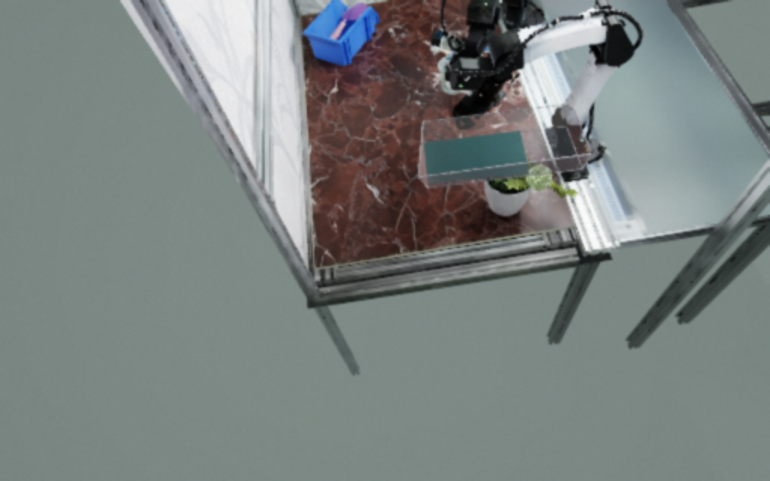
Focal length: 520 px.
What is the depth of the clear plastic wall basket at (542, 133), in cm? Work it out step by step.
True size ≈ 33.2 cm
Edge pixels: (419, 155), (584, 135)
Size in pixels = √((584 - 419)² + (155 - 135)²) = 166 px
Distance from the camera = focal length × true size / size in pixels = 520 × 33.2 / 166 = 104.0 cm
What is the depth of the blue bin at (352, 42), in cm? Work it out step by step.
True size ≈ 17.5 cm
Edge pixels: (322, 11), (360, 47)
Size in pixels = √((360 - 322)² + (47 - 11)²) = 52 px
Distance from the camera = focal length × true size / size in pixels = 520 × 17.5 / 52 = 175.0 cm
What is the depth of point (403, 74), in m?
1.746
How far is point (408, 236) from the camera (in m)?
1.417
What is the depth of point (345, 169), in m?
1.564
